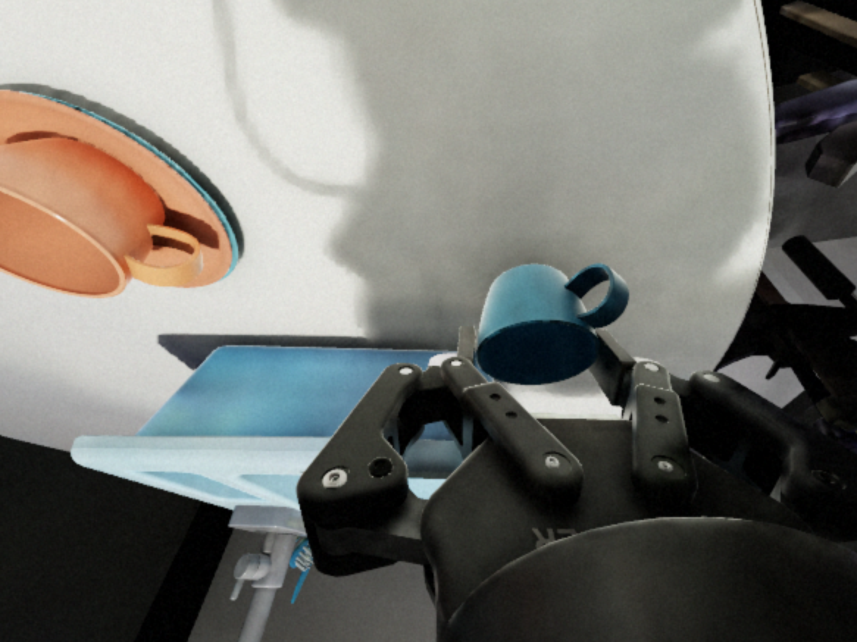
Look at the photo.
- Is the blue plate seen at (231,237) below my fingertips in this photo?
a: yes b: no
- b
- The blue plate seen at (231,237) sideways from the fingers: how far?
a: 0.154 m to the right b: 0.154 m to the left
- b
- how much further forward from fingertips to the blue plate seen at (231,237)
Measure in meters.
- 0.012 m
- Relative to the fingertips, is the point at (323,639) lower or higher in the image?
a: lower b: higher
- a
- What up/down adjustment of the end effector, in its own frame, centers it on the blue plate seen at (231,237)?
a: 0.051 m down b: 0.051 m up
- b
